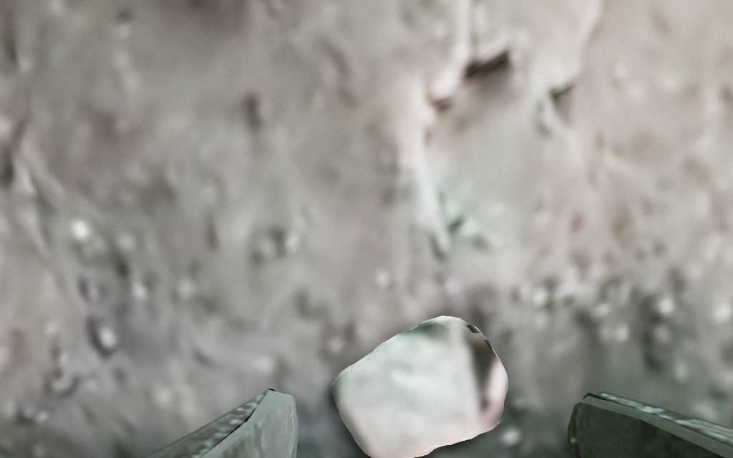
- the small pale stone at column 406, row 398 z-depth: 99 millimetres
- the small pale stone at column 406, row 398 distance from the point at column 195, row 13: 82 millimetres
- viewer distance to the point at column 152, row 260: 105 millimetres
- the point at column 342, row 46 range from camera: 100 millimetres
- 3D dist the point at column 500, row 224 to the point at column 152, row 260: 68 millimetres
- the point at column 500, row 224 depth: 106 millimetres
